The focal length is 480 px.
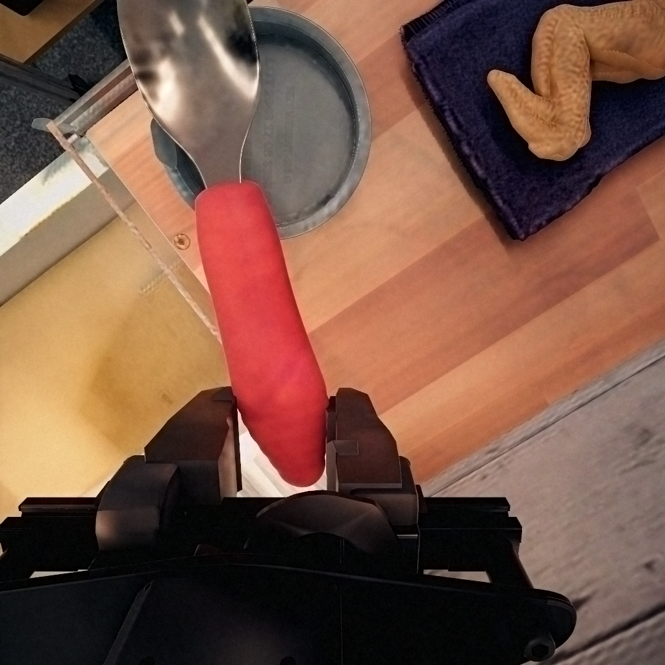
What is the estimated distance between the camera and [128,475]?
0.087 m

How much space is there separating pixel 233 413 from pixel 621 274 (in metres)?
0.213

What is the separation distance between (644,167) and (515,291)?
80mm

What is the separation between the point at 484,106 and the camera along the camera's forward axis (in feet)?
0.661

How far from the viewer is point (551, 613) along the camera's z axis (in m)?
0.072

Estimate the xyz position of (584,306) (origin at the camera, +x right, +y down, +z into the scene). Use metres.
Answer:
(0.128, -0.013, 0.243)

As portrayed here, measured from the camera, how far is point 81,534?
8.8cm

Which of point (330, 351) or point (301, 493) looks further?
point (330, 351)

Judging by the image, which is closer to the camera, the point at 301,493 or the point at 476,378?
the point at 301,493

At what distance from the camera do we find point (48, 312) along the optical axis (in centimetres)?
34.0

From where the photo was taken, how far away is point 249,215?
10.9 centimetres

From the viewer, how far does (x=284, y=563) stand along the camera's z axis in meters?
0.070

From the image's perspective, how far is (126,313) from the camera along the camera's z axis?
13.48 inches

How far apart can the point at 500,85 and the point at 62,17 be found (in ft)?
1.765

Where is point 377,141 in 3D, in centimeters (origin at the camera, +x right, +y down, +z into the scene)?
(2.1, -8.8, 21.9)

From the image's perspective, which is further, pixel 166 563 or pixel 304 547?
pixel 304 547

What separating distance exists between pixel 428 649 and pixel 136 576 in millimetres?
46
